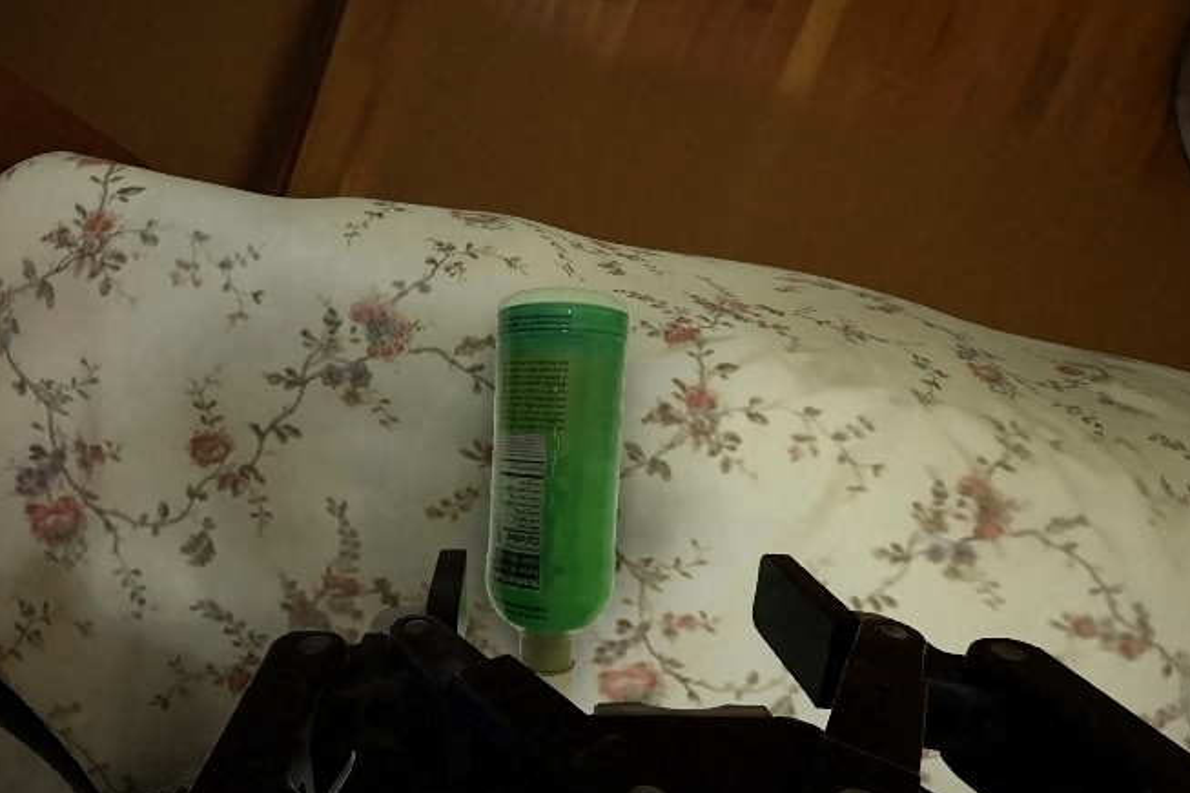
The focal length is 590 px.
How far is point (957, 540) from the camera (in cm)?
33.5
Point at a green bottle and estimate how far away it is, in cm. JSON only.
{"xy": [554, 569], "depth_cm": 27.6}
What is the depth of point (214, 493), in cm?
33.4
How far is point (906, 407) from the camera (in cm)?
35.6
